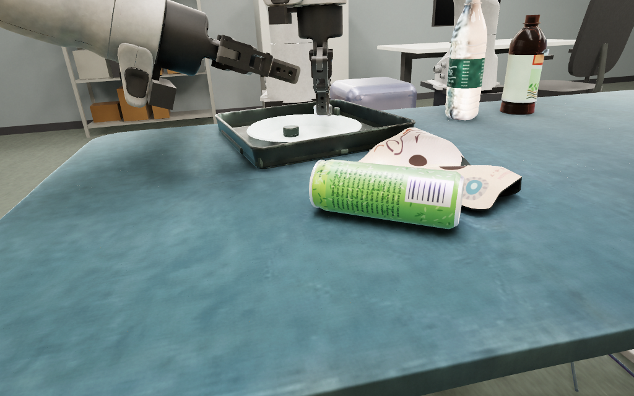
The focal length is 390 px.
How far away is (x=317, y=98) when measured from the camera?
679 mm

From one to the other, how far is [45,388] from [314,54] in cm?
55.4

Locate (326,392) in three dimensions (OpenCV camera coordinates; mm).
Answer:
(5, 109, 219)

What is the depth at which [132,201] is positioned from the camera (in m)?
0.47

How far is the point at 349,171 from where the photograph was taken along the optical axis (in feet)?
1.28

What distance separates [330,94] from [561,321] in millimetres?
1033

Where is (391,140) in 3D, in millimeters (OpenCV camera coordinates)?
(109, -85, 574)

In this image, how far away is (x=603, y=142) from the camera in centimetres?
61.9

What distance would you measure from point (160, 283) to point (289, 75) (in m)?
0.29

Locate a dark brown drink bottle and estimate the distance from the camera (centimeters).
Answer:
[524,75], 78.2 centimeters

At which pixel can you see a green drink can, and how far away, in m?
(400, 190), 0.365 m

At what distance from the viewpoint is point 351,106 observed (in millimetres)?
815

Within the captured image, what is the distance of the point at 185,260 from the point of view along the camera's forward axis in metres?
0.34

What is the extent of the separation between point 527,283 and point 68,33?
0.48 metres

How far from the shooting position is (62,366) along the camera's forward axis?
0.783 feet

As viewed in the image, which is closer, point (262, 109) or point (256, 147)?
point (256, 147)

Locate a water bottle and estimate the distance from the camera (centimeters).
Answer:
[469,42], 72.2 centimeters

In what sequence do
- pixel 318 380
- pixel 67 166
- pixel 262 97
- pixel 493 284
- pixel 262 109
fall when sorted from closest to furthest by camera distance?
1. pixel 318 380
2. pixel 493 284
3. pixel 67 166
4. pixel 262 109
5. pixel 262 97

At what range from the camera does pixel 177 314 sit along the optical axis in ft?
0.92

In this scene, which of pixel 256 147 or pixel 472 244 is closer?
pixel 472 244
